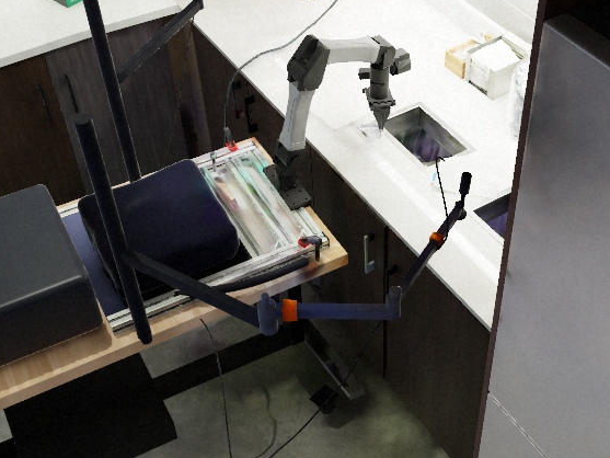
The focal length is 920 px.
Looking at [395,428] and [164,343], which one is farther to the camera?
[164,343]

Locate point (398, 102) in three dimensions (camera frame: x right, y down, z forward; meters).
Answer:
(0.295, -0.400, 2.904)

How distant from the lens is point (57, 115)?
3453mm

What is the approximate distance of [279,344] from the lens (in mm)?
3143

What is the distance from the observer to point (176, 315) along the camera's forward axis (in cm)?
245.7

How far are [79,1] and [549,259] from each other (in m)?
2.246

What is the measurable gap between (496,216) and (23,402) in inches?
61.89

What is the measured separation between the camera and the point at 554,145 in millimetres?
1681

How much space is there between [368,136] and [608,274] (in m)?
1.162

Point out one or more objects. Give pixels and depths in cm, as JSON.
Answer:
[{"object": "cupboard door", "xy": [451, 355], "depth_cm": 252.6}, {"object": "napkin holder", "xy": [499, 80], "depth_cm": 284.3}]

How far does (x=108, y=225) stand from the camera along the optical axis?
210.4 centimetres

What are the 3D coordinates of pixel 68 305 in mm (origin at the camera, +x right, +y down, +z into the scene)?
(-591, 191, 2320)

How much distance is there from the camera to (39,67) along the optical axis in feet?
10.818

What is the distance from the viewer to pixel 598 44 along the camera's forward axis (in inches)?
59.68

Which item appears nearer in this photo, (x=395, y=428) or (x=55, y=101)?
(x=395, y=428)

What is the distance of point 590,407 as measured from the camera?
1927 millimetres

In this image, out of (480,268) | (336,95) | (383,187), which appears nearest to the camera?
(480,268)

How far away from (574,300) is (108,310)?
122.0 cm
